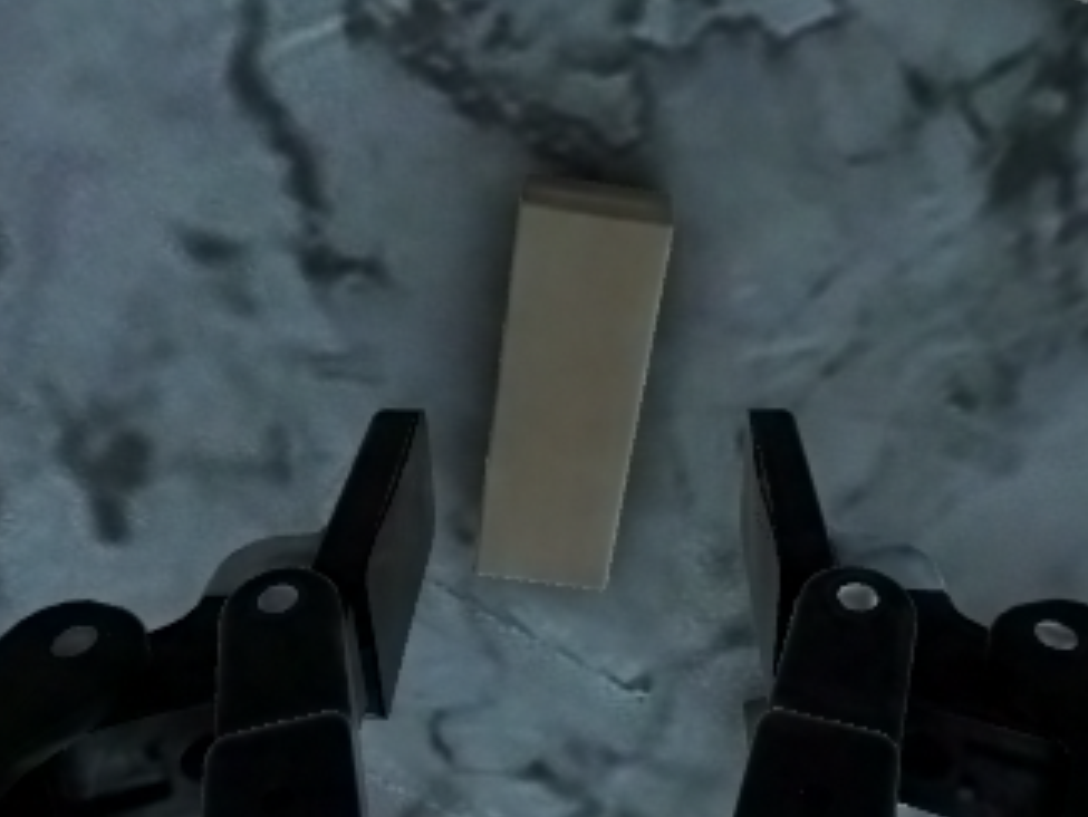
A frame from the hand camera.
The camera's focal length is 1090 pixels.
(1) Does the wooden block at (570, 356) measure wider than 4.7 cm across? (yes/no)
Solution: No.
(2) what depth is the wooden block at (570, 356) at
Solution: 18.3 cm.
